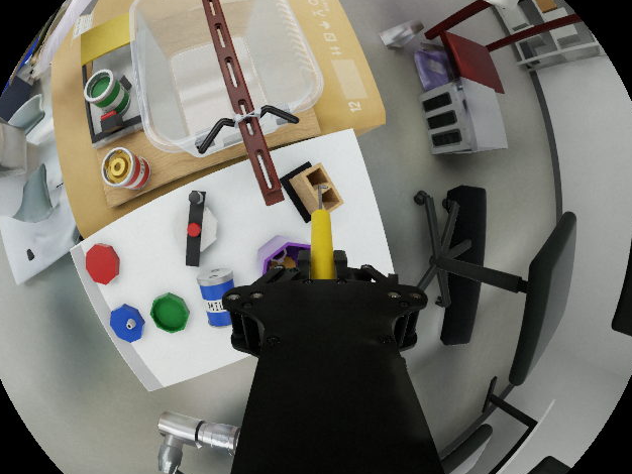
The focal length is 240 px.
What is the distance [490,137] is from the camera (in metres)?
0.71

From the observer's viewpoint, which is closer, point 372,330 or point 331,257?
point 372,330

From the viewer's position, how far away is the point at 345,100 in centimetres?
40.2

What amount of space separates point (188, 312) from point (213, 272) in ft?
0.27

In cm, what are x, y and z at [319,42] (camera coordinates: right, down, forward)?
(0.8, -38.8, 36.4)

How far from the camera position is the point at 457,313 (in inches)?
40.93

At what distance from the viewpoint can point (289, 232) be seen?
0.36 meters

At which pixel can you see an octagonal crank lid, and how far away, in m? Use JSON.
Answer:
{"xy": [196, 238], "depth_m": 0.295}

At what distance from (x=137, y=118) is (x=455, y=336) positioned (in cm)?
150.8

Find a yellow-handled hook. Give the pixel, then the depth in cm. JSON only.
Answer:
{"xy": [319, 229], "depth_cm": 17.8}

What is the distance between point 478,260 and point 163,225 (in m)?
1.32

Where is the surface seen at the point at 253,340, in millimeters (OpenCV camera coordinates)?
(-27, 44, 93)

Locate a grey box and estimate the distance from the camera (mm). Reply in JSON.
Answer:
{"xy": [475, 131], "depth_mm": 668}

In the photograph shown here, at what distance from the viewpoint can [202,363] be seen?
13.26 inches

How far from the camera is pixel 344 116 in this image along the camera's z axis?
1.335ft

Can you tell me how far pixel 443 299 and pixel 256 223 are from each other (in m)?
0.93

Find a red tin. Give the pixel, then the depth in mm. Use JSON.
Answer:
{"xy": [141, 175], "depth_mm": 269}

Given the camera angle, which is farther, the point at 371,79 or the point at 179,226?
the point at 371,79

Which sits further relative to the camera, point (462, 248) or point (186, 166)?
point (462, 248)

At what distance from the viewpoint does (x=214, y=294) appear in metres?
0.28

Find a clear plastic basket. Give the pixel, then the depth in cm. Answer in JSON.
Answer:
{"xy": [240, 58], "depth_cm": 31.4}

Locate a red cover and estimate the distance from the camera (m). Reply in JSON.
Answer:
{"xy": [104, 256], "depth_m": 0.252}

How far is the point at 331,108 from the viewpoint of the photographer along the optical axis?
0.40 m
